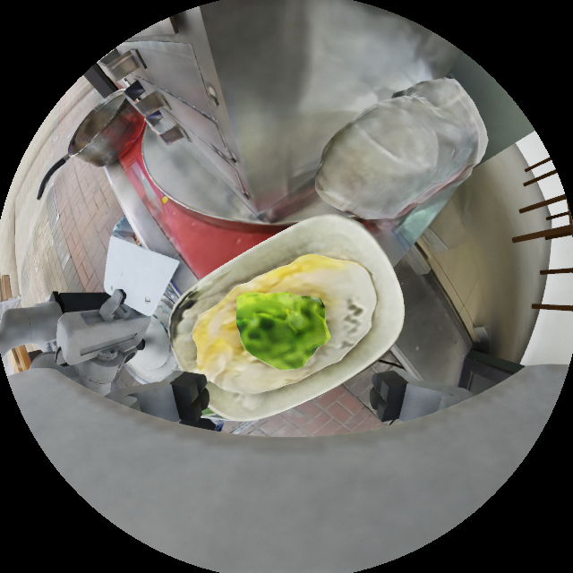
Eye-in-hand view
distance from camera to the metal saucepan @ <130, 122> (inches) ... 8.2
nearer of point <98, 397> and the white rectangular slab @ <141, 280> ... point <98, 397>
the grey steel steamer drawer @ <197, 96> depth value (inches) ... 2.6
point <196, 194> camera range (inches) ... 8.8
point <248, 385> distance from viewpoint (inches) ... 5.8
lens-to-point <416, 106> distance (inches) ... 3.3
depth reading for point <330, 159> (inches) ... 5.3
true distance the grey steel steamer drawer @ <197, 96> to point <389, 256> (inches) ... 11.1
